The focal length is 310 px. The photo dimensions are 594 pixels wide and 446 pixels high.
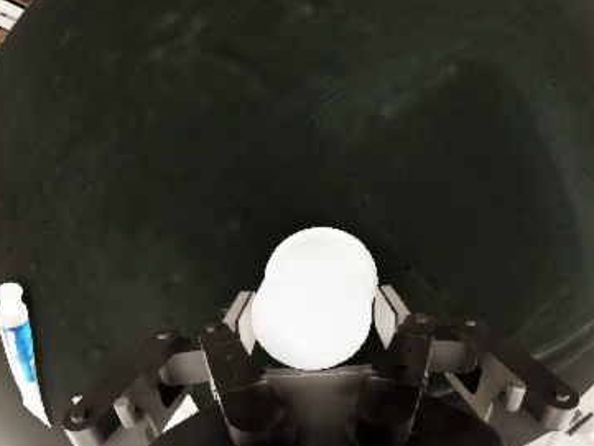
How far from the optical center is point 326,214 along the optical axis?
0.194 meters

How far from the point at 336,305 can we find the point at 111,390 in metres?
0.098

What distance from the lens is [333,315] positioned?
134mm

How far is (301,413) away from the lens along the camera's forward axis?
6.2 centimetres

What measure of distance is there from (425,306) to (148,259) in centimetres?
20.0

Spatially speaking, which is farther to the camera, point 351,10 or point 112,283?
point 112,283

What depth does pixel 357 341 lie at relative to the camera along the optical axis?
0.135m

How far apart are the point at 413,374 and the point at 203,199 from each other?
0.167 m

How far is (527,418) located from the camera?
0.052m

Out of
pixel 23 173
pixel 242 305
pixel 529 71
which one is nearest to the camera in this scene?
pixel 242 305

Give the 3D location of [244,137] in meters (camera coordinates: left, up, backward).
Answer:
(0.033, 0.054, -0.189)

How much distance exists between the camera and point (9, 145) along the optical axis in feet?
0.639

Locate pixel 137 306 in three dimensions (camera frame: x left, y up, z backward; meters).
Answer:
(0.124, -0.061, -0.209)

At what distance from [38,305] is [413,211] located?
33.4 centimetres

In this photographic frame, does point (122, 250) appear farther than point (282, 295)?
Yes

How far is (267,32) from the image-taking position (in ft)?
0.583

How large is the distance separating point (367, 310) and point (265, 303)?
0.152 feet

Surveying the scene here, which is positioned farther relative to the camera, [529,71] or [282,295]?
[529,71]

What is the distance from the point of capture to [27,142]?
19.4 cm

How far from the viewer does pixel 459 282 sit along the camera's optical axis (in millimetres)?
196

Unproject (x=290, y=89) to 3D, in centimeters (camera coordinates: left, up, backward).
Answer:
(0.5, 8.4, -18.3)

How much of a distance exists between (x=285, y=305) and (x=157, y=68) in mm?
180

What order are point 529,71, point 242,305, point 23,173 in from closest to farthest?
point 242,305
point 529,71
point 23,173
